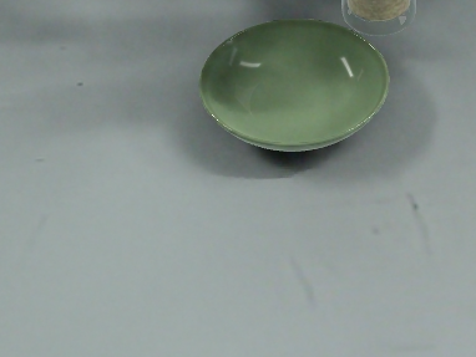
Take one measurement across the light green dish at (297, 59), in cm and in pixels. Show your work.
Physical size ≈ 10.0 cm
Edge pixels: (198, 85), (388, 85)
Size in the image = 388 - 198 = 190 px
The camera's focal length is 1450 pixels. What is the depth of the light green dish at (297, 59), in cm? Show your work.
Depth = focal length * physical size / size in the image = 1450 * 10.0 / 190 = 76.3 cm
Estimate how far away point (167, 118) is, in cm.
77.5
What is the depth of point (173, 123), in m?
0.772
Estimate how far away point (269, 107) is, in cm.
77.5
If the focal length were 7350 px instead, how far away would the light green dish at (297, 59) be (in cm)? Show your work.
Depth = focal length * physical size / size in the image = 7350 * 10.0 / 190 = 386.8 cm
